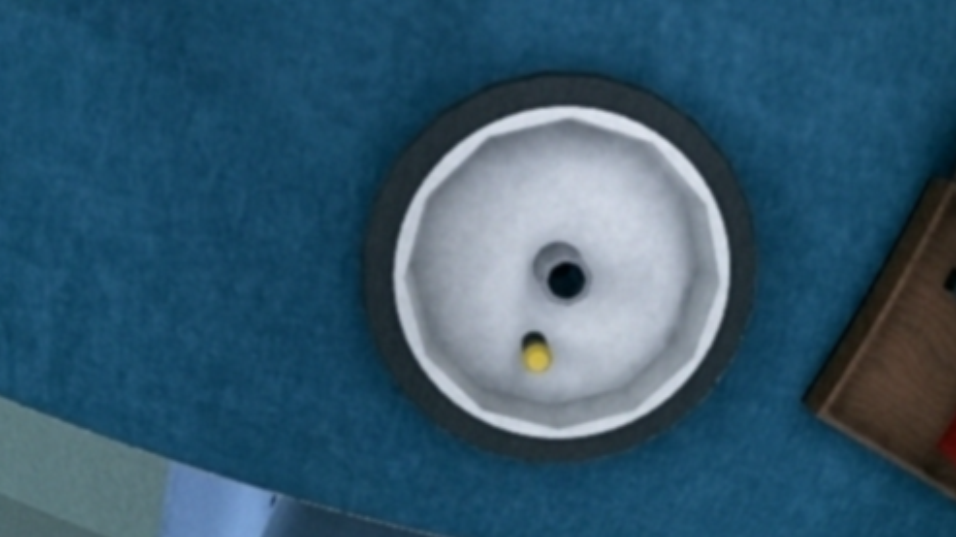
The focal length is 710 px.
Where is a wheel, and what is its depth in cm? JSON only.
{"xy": [489, 198], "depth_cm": 25.4}
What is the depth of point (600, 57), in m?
0.246
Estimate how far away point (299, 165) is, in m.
0.256
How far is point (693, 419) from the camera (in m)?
0.278
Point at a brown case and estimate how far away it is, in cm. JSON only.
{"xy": [929, 330], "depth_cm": 26.5}
